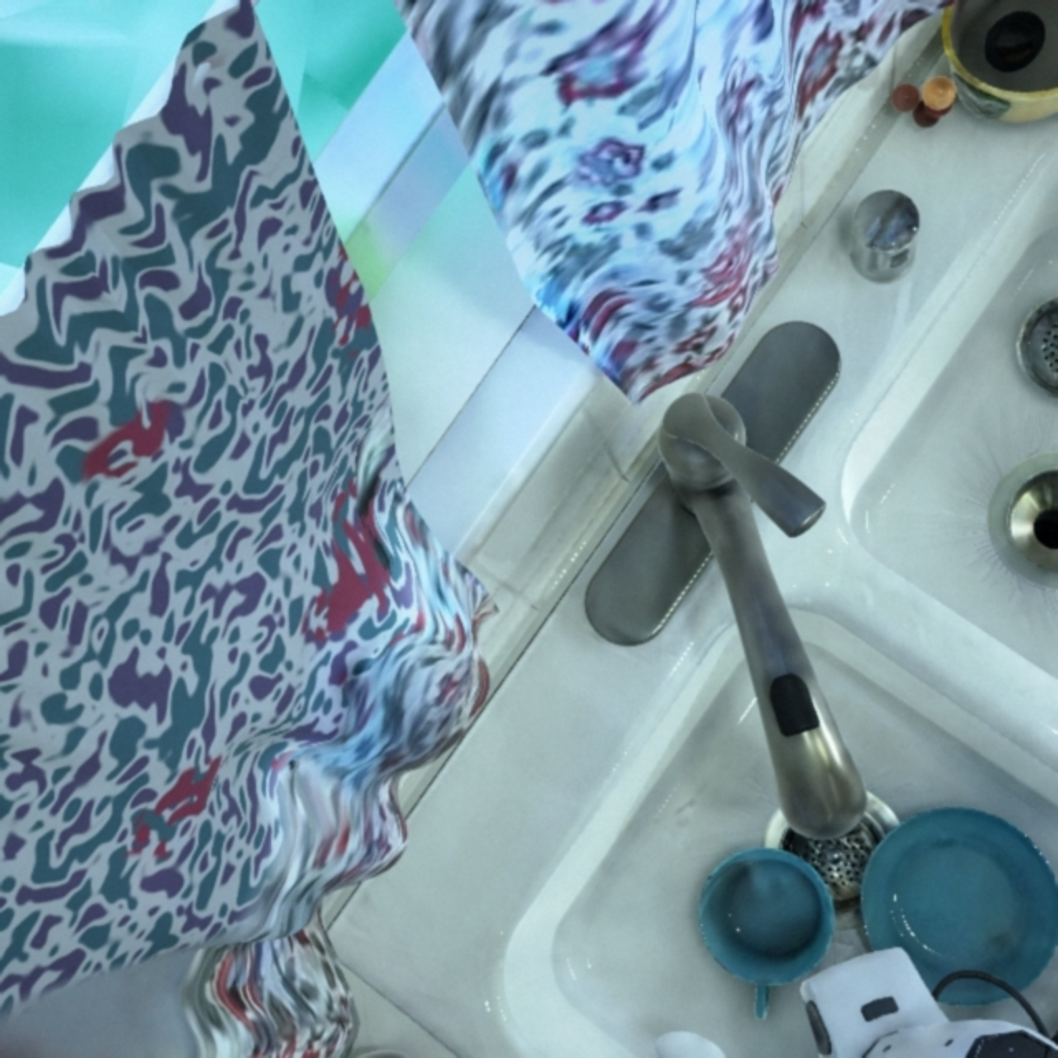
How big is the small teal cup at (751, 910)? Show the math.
Actual span ≈ 10.1 cm
Opposite edges: (712, 871), (811, 970)
Apparent span = √((811 − 712)² + (970 − 871)²) = 140 px
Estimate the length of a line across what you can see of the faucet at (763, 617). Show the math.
Actual span ≈ 23.3 cm
Opposite edges: (718, 478), (836, 837)
Apparent span = √((836 − 718)² + (837 − 478)²) = 378 px
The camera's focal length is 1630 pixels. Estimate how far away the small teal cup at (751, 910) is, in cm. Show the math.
Distance = focal length × actual span / apparent span = 1630 × 10.1 / 140 = 117.6 cm
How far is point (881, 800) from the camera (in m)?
1.28
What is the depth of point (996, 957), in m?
1.24
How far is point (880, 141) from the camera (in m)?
1.16
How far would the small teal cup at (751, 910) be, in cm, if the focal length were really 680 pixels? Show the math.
Distance = focal length × actual span / apparent span = 680 × 10.1 / 140 = 49.1 cm
